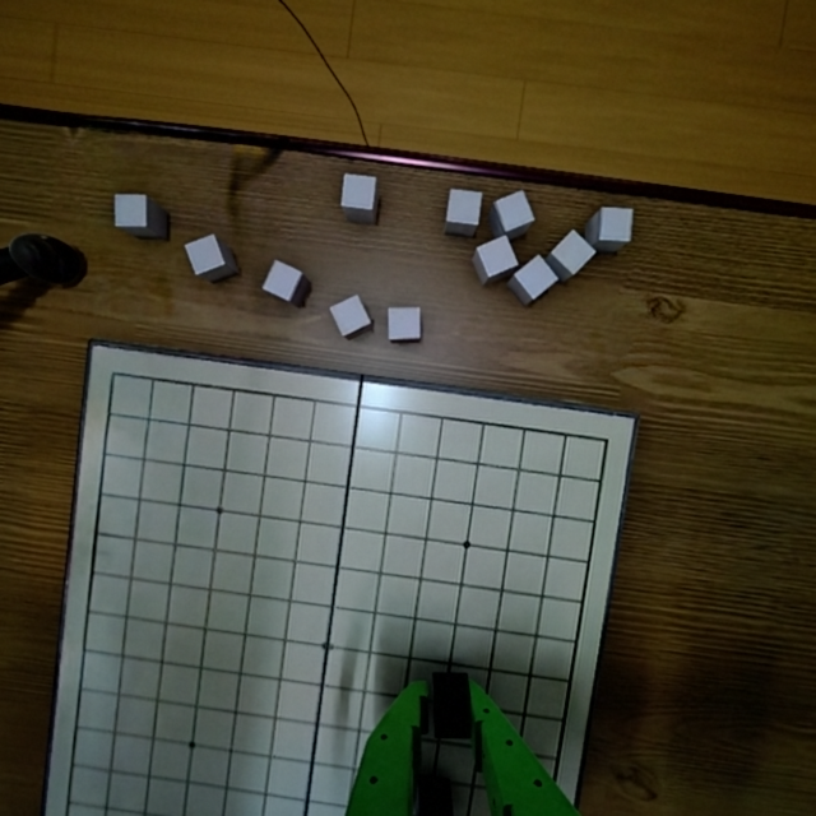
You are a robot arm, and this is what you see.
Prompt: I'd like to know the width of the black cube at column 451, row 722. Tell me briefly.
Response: About 0.4 in.

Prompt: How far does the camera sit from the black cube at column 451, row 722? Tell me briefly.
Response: The camera is 3.8 in from the black cube at column 451, row 722.

